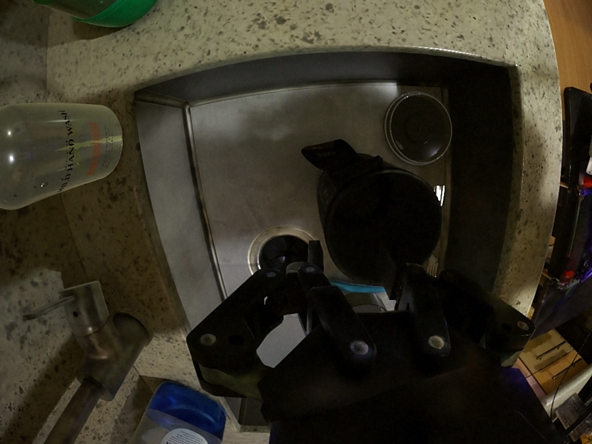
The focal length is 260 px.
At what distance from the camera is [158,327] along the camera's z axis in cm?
27.3

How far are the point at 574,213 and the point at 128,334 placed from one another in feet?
2.65

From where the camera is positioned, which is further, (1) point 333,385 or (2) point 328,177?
(2) point 328,177

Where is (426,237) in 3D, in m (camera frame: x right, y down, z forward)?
(0.123, 0.014, 0.228)

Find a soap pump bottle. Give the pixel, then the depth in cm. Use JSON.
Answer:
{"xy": [55, 150], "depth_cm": 12.0}

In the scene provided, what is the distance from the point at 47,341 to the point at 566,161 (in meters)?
0.85

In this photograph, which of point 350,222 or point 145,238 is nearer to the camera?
point 145,238

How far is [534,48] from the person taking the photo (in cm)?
15.9

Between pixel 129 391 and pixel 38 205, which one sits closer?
pixel 38 205

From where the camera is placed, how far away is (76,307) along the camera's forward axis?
179mm

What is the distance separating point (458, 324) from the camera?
4.36 inches

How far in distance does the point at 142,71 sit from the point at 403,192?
0.981ft

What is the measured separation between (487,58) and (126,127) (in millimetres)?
350

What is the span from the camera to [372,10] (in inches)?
6.53

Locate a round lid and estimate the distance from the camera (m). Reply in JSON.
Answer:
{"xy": [426, 143], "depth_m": 0.348}

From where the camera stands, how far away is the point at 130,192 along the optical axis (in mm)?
219

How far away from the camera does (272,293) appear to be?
116 millimetres

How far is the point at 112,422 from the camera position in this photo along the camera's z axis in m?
0.22

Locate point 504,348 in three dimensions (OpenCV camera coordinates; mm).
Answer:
(81, 49, 72)
